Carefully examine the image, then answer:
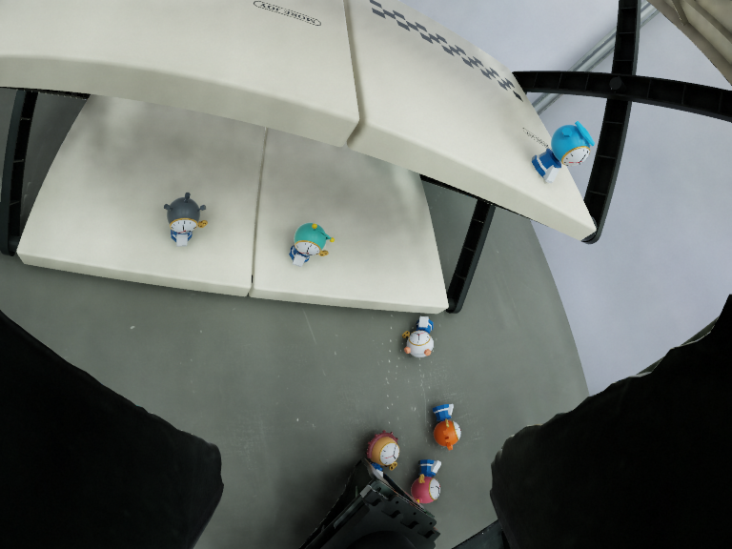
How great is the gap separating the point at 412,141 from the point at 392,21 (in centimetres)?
16.0

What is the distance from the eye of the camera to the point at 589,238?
275 mm

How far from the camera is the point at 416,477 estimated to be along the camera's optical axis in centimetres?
32.9

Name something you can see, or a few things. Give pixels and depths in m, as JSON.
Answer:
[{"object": "blue toy", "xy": [577, 137], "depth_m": 0.199}, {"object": "pink toy", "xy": [427, 491], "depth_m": 0.299}, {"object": "dark grey toy", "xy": [190, 213], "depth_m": 0.256}, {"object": "teal toy", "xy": [305, 240], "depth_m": 0.303}, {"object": "orange toy", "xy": [441, 433], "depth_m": 0.343}]

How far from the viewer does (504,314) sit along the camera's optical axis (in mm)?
512

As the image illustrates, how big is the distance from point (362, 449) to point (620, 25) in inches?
20.72

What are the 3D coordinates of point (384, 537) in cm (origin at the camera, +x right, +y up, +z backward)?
(1.3, -17.8, -19.4)

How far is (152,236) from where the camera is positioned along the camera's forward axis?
0.900ft

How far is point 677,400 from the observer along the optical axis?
0.021m

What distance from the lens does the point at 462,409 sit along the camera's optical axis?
39.7 cm

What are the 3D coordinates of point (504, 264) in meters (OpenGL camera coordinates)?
(0.235, 0.017, -0.567)

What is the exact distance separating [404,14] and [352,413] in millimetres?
384

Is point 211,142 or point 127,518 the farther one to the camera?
point 211,142

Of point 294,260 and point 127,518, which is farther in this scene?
point 294,260

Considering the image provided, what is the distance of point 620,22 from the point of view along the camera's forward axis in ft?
0.788

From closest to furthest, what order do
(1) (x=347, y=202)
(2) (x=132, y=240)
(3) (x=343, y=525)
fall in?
(3) (x=343, y=525)
(2) (x=132, y=240)
(1) (x=347, y=202)

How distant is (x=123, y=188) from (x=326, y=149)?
24.7cm

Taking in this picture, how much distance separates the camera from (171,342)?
0.271 meters
